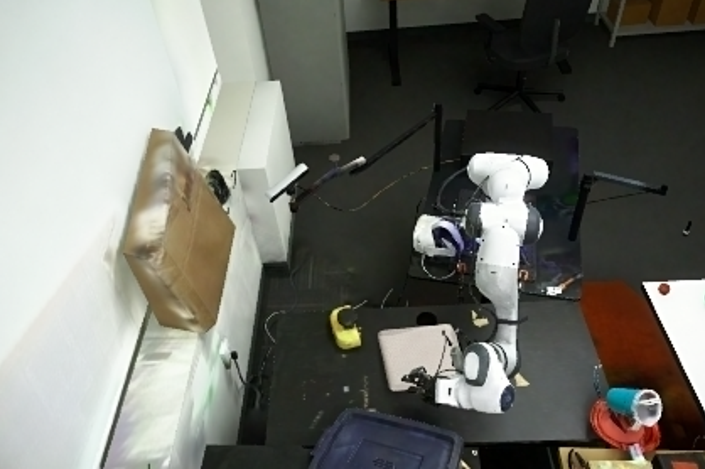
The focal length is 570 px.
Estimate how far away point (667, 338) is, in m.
1.956
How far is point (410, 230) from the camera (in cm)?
332.9
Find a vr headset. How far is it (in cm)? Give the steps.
Pixel: (424, 240)
Edges: (413, 240), (461, 240)
Apparent size = 461 - 413 = 48 px
True size ≈ 17.7 cm
Distance from the camera = focal length · true size / apparent size = 570 · 17.7 / 48 = 210.2 cm
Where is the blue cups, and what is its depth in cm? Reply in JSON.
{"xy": [624, 400], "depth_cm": 155.6}
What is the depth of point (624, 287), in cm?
288.9
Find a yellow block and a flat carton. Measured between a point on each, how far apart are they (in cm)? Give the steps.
Yellow block: pixel (344, 341), depth ≈ 188.9 cm
Flat carton: pixel (188, 292), depth ≈ 189.9 cm
Difference in the image plane ≈ 54.6 cm
Depth difference = 189.9 - 188.9 = 1.0 cm
Distance = √(difference in the image plane² + depth difference²) = √(54.6² + 1.0²) = 54.6 cm
